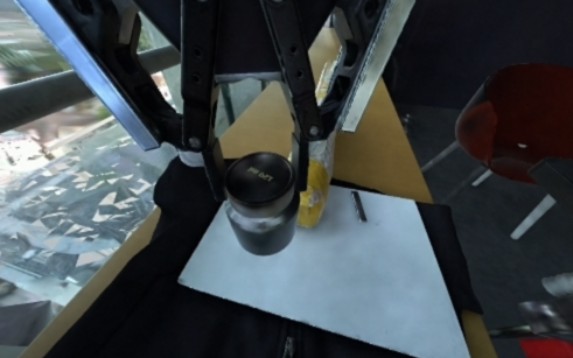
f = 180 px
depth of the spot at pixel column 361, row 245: 23.9 cm
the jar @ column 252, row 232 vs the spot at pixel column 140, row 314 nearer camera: the jar @ column 252, row 232
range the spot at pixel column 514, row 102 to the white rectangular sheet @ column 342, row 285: 158.4 cm
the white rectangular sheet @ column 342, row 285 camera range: 20.5 cm
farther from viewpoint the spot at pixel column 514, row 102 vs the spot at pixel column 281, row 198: the spot at pixel column 514, row 102
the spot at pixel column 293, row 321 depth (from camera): 18.9 cm
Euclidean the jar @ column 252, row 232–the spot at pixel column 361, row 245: 17.8 cm
